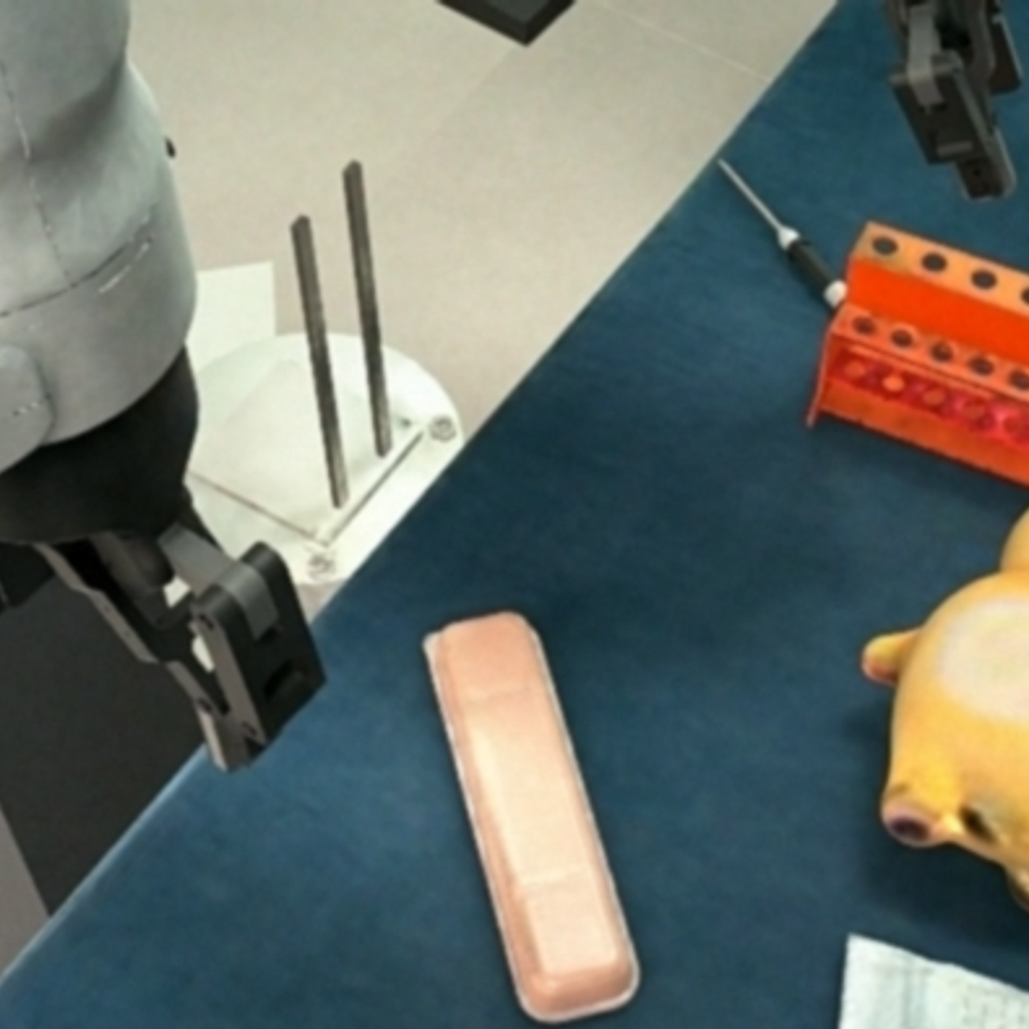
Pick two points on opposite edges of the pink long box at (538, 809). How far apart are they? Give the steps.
Physical size ≈ 4.6 cm
Endpoints: (479, 825), (580, 798)
Apparent size = √((580 − 479)² + (825 − 798)²) = 105 px
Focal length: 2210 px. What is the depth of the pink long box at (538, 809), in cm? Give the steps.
Depth = focal length × physical size ÷ apparent size = 2210 × 4.6 ÷ 105 = 96.8 cm
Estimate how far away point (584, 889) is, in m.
0.930
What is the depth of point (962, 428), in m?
1.063
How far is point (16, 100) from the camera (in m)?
0.425
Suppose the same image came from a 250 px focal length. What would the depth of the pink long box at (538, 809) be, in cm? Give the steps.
Depth = focal length × physical size ÷ apparent size = 250 × 4.6 ÷ 105 = 11.0 cm
